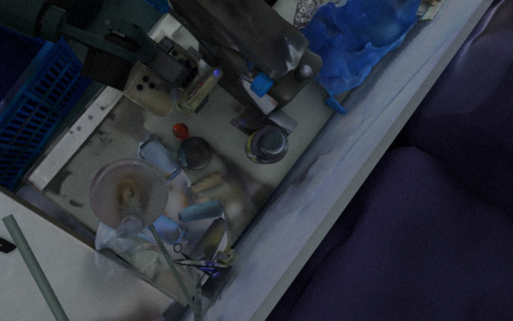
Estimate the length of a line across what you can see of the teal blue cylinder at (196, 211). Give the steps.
Actual size ≈ 11.7 cm
Opposite edges: (178, 216), (222, 206)
Apparent size = √((222 − 178)² + (216 − 206)²) = 45 px
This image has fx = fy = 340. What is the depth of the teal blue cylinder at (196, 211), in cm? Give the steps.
Distance from the camera = focal length × actual size / apparent size = 340 × 11.7 / 45 = 88.4 cm
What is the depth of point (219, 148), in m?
0.939
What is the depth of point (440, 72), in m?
0.691
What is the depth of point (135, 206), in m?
0.621
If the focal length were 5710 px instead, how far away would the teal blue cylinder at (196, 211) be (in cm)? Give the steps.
Distance from the camera = focal length × actual size / apparent size = 5710 × 11.7 / 45 = 1484.6 cm
